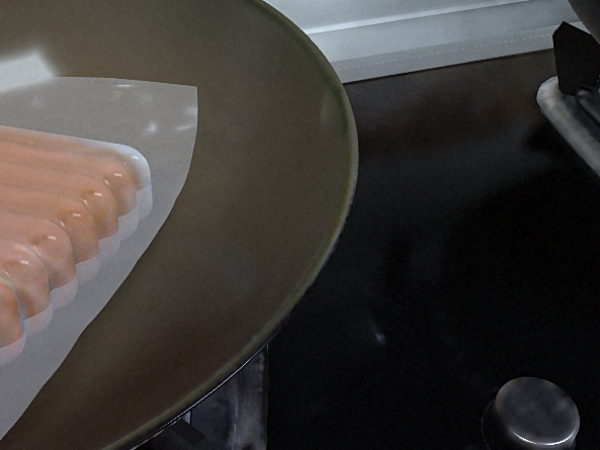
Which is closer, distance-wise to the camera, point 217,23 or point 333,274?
point 217,23

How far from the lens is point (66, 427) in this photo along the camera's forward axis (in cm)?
31.0

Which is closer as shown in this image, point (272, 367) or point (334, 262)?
point (272, 367)

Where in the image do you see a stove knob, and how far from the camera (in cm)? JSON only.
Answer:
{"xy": [539, 416], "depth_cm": 39.0}

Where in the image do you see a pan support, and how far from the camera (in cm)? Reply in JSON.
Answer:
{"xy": [569, 47], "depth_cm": 60.0}

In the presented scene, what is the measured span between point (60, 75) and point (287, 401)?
229 millimetres

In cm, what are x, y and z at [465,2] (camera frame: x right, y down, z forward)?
(15.7, -21.2, 74.6)

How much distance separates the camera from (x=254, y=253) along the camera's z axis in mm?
351

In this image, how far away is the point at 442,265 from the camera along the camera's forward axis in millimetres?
493

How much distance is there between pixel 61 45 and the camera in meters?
0.448

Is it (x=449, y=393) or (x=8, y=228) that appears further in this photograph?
(x=449, y=393)

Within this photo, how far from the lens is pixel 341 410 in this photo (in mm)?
414

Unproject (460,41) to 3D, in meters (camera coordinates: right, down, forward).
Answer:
(0.143, -0.163, 0.700)

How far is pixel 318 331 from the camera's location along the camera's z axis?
45.2cm

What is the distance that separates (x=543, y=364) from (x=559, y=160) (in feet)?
0.620

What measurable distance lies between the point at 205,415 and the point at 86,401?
96 millimetres

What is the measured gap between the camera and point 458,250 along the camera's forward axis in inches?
19.82

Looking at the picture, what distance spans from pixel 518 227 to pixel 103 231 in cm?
28.8

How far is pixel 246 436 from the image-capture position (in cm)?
39.0
